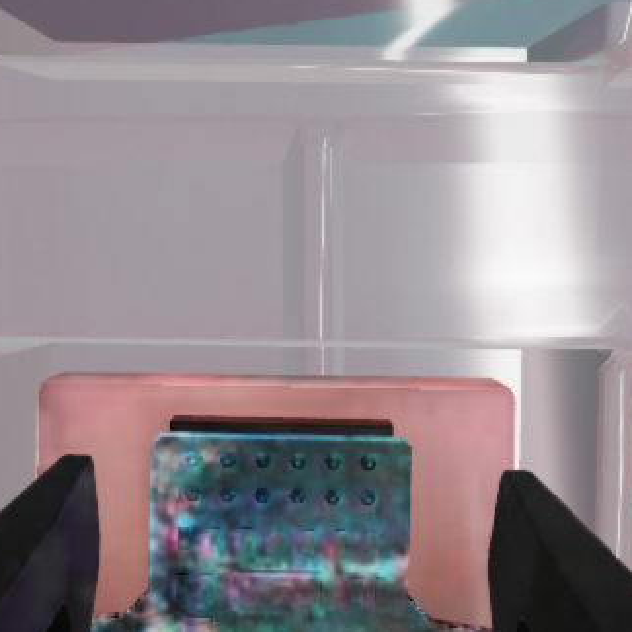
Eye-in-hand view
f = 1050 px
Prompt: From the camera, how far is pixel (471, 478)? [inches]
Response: roughly 5.1 inches

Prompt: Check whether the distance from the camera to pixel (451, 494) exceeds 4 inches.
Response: yes

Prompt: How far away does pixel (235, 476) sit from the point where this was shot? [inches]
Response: roughly 4.8 inches

